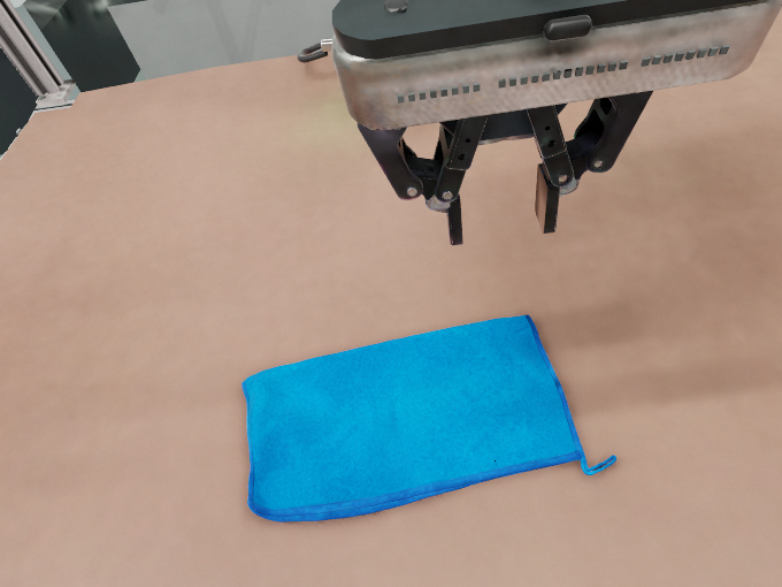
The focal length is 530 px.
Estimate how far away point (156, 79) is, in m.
0.986
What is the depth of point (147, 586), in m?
0.422
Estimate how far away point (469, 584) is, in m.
0.398
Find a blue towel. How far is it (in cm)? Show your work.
Pixel: (321, 454)
Edges: (248, 448), (564, 393)
Span in pixels = √((564 − 248)² + (448 − 393)²) = 321 px
True span ≈ 29.2 cm
Distance from the camera = focal length × true span / span in pixels = 530 × 29.2 / 321 = 48.2 cm
